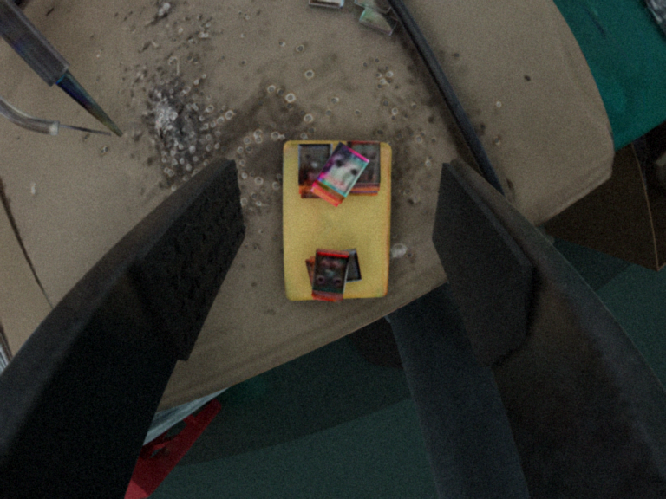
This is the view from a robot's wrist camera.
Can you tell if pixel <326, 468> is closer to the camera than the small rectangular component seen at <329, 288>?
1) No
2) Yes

1

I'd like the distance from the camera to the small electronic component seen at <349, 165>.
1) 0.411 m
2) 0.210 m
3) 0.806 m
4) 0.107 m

4

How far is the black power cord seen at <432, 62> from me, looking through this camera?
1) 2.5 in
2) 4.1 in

2

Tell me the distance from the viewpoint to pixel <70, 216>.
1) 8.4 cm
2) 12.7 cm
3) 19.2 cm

2

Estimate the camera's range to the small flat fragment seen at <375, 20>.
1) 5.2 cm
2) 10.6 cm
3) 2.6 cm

2

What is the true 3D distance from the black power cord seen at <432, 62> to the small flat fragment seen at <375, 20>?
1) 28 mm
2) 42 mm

1

